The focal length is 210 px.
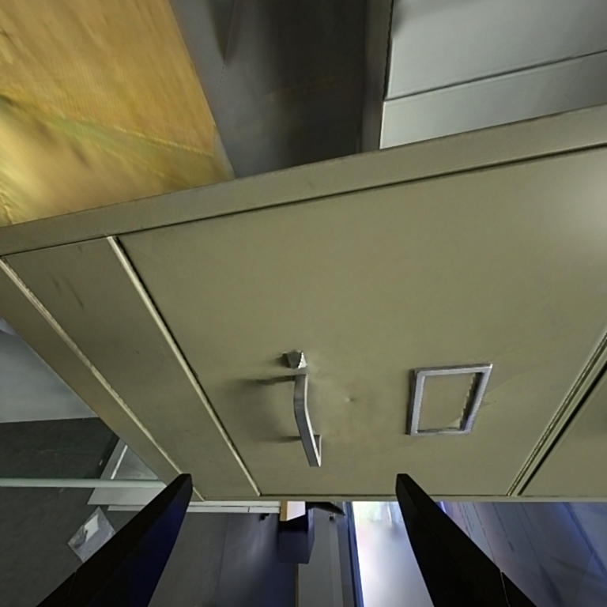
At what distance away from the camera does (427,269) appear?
12.9cm

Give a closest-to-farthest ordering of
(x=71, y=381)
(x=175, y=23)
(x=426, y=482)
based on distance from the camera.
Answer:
(x=71, y=381)
(x=426, y=482)
(x=175, y=23)

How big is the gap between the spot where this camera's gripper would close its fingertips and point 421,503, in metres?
0.048

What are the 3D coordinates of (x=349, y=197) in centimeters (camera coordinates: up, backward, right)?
(5.6, -11.3, 2.4)

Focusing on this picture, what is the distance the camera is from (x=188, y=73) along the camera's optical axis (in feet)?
1.554

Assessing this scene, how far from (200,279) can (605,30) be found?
1039 millimetres

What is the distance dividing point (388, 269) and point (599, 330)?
14.9cm

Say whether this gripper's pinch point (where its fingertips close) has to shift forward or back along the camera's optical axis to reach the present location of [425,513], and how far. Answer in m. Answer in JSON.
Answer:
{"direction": "back", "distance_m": 0.019}

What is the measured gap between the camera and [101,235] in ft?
0.423

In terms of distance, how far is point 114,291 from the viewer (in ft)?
0.485

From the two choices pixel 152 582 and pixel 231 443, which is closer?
pixel 152 582

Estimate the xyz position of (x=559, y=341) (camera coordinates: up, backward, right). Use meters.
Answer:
(-0.026, -0.147, 0.177)

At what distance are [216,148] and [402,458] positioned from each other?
2.473 feet

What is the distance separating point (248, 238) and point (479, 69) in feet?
2.739

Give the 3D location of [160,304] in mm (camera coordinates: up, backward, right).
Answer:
(-1, -154, -103)

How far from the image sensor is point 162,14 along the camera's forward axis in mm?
406

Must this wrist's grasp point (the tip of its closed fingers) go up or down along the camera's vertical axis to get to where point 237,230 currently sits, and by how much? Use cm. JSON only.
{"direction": "up", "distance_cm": 11.9}

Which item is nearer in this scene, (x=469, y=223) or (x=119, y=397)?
(x=469, y=223)

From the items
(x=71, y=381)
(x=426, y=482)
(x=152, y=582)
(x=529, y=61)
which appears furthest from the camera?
(x=529, y=61)

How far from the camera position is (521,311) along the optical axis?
138 mm

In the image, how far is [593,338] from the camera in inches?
5.68

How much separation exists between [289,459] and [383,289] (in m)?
0.227

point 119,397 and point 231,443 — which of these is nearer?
point 119,397

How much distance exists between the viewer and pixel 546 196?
0.351 ft

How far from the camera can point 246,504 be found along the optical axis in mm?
845

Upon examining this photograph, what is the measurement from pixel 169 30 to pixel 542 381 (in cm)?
79.4

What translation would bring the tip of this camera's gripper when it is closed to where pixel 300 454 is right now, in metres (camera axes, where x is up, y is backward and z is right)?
(-0.092, -0.148, 0.001)
